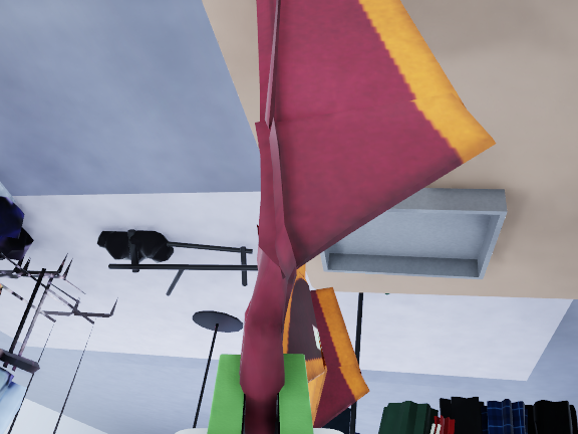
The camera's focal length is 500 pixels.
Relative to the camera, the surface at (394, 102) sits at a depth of 0.168 metres.
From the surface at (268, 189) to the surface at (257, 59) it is 0.469 metres.
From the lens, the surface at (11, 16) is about 1.716 metres away.
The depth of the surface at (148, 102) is 1.977 metres.
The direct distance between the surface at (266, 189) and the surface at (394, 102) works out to 0.054 metres.
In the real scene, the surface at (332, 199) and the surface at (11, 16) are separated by 1.959 metres, point to point.
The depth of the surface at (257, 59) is 0.584 metres.
